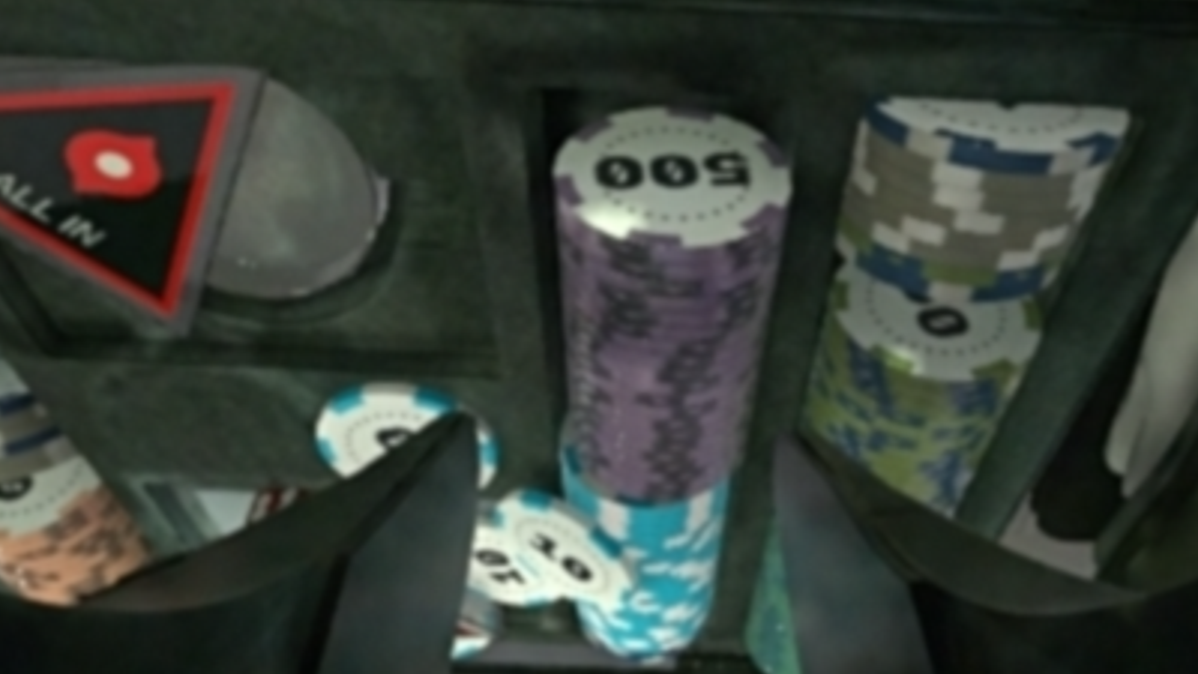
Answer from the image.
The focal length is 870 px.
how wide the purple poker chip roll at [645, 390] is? ~3.7 cm.
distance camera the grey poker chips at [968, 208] ~12.4 cm.
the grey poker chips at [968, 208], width ~3.6 cm.
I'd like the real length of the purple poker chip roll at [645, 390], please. ~7.6 cm.
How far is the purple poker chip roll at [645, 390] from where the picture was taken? ~15.5 cm.
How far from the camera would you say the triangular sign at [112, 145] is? ~13.9 cm.
